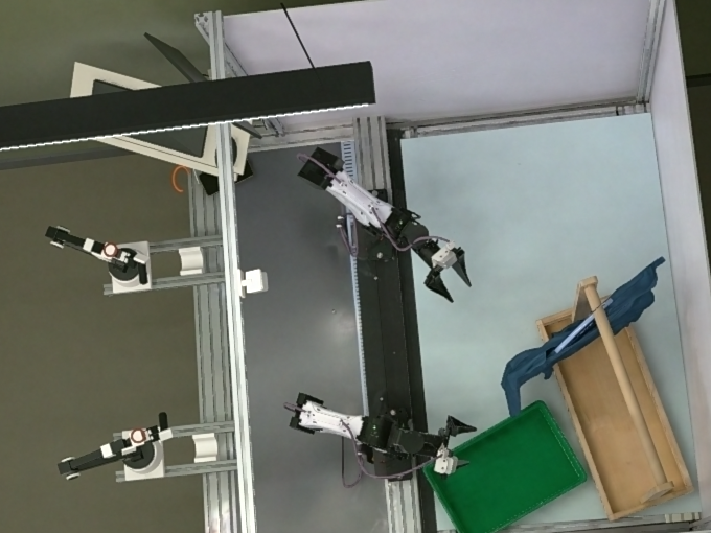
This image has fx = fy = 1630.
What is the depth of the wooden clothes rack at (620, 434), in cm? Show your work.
Real span ≈ 57.2 cm
Edges: (575, 301), (652, 506)
Span in the image = √((652 - 575)² + (506 - 301)²) = 219 px
Depth = focal length · real span / span in the image = 1630 · 57.2 / 219 = 425.7 cm
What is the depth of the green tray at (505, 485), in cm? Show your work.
Real span ≈ 37.4 cm
Edges: (444, 508), (565, 438)
Span in the image = √((565 - 444)² + (508 - 438)²) = 140 px
Depth = focal length · real span / span in the image = 1630 · 37.4 / 140 = 435.4 cm
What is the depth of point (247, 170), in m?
4.606
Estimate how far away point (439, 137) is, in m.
4.576
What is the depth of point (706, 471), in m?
4.075
